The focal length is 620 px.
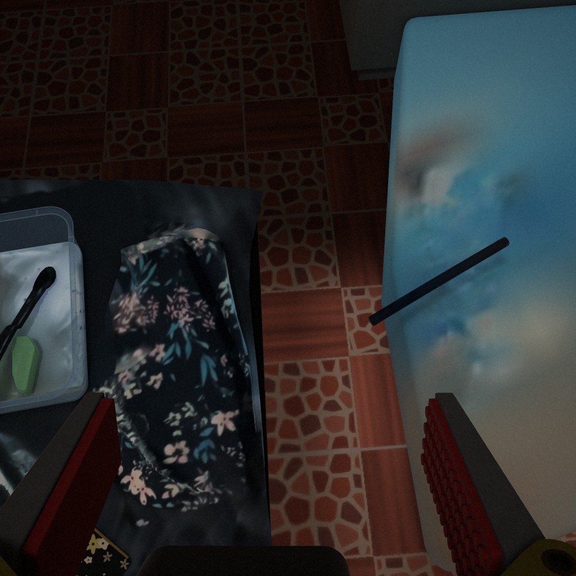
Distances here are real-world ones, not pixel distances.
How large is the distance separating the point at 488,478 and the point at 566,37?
116.6 centimetres

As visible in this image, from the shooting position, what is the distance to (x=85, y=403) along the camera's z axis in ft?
0.54

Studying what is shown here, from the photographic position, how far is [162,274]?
62.3 cm

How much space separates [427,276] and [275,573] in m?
0.86

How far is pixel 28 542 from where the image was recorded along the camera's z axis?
11.9cm

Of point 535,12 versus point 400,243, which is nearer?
point 400,243

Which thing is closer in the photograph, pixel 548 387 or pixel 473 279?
pixel 548 387

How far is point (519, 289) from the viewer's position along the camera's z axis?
0.89 metres

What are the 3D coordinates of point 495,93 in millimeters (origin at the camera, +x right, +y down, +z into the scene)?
(349, -327, 1044)

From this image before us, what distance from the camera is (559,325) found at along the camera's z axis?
86.4 cm

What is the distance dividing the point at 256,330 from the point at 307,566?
1.831 feet

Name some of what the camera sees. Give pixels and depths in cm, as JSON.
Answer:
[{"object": "green soap bar", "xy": [24, 349], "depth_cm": 58.4}, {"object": "black brush", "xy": [49, 280], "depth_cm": 62.3}, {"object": "dark floral cloth", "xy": [180, 395], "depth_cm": 58.2}]

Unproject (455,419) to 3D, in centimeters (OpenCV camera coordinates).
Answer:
(4.2, 3.3, 15.6)

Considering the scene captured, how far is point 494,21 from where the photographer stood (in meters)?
1.12

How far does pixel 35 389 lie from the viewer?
58.4 cm

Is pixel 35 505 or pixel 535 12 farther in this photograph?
pixel 535 12

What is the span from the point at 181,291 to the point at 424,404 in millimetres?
385

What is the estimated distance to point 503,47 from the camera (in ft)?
3.57
